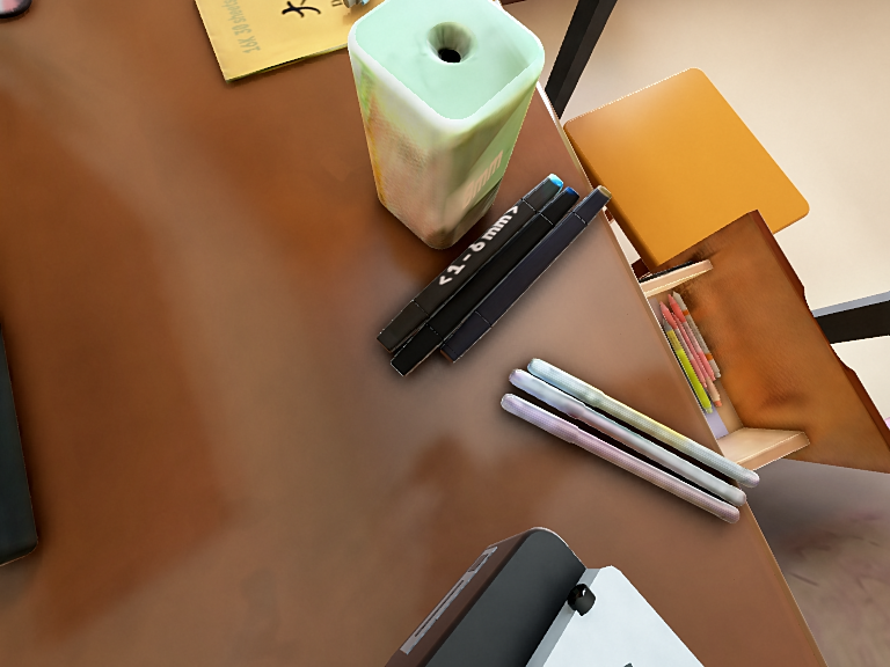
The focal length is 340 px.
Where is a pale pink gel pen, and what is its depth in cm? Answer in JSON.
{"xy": [595, 446], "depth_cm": 19.1}
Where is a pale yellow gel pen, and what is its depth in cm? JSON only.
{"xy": [713, 456], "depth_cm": 19.4}
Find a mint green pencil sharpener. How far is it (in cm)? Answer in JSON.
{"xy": [456, 73], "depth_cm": 12.8}
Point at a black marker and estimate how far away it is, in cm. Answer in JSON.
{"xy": [553, 251], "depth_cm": 20.9}
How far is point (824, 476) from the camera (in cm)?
65.0
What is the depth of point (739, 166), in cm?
65.0
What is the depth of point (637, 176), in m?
0.630
